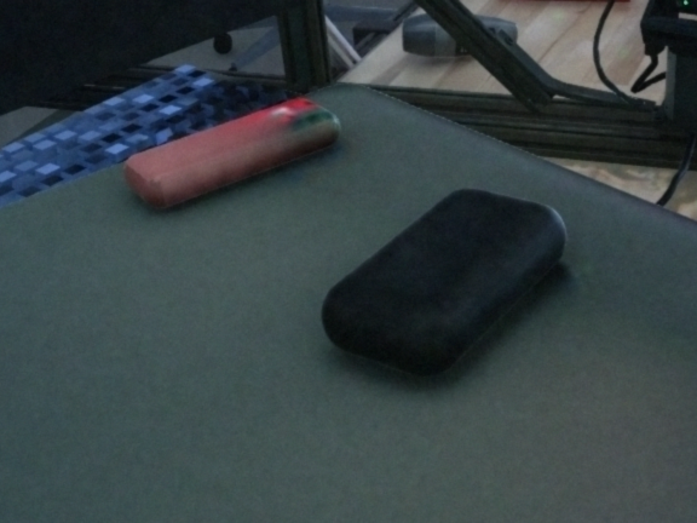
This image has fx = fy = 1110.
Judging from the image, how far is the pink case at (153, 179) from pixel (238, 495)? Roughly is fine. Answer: Approximately 23 cm
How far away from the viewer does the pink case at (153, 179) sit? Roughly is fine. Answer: Approximately 57 cm
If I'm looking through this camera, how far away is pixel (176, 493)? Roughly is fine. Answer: Approximately 39 cm
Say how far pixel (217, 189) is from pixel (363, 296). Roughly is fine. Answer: Approximately 19 cm
